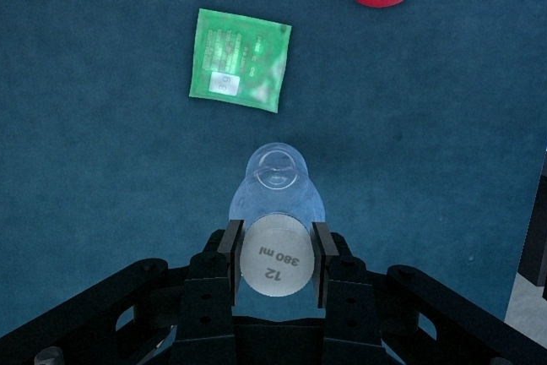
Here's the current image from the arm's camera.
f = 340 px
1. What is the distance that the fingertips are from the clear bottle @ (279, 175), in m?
My estimate: 0.042 m.
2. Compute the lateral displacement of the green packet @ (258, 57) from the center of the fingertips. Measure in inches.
0.8 in left, roughly.
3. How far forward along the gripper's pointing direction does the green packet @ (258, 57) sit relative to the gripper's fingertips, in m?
Roughly 0.229 m.
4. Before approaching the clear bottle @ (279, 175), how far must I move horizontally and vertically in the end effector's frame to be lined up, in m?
It's 0.001 m right and 0.025 m up.
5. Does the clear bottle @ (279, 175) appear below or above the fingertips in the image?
The clear bottle @ (279, 175) appears above the fingertips in the image.
